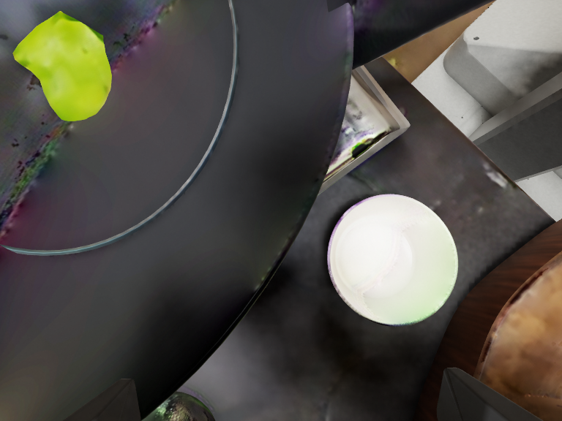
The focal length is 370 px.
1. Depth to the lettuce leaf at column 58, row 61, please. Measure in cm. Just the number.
24.5
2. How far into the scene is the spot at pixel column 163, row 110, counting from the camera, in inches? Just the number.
9.4
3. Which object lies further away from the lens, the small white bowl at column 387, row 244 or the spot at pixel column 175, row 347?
small white bowl at column 387, row 244
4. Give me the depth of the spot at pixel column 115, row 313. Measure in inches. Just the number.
7.1
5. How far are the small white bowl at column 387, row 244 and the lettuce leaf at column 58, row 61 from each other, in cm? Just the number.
31.0
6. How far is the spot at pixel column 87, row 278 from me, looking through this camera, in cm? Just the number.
20.7
